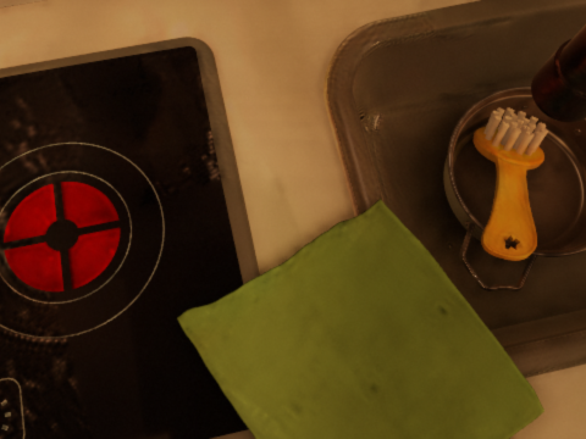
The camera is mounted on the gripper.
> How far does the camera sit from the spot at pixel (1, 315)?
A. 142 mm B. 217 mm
B
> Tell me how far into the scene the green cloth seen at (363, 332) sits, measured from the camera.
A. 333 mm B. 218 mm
B
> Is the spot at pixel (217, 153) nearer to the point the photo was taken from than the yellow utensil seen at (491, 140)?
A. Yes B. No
A
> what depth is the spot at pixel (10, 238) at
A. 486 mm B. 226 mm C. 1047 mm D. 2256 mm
B
